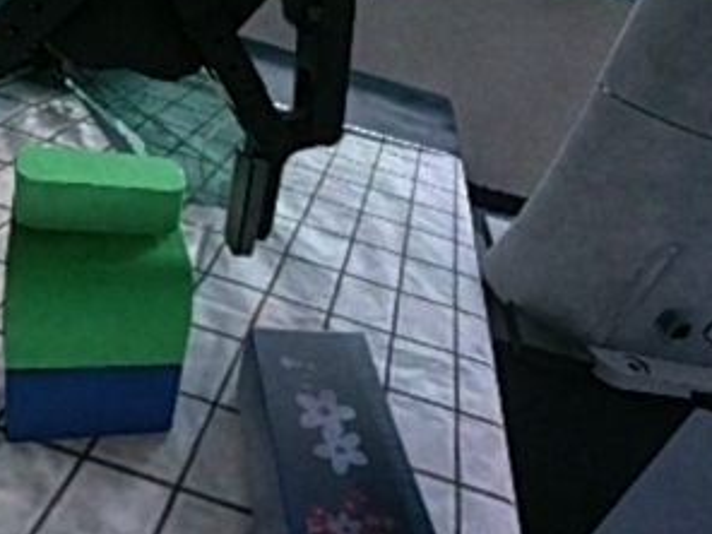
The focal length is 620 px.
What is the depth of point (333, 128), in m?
0.216
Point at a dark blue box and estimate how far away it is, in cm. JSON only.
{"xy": [321, 412], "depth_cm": 24.0}
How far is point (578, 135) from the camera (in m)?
0.381
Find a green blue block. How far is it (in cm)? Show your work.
Location: (131, 309)
Edge pixels: (98, 152), (98, 365)
Apparent span = 365 − 152 = 213 px
Physical span ≈ 8.0 cm
Depth = focal length × physical span / apparent span = 620 × 8.0 / 213 = 23.3 cm
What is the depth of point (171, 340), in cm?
23.1
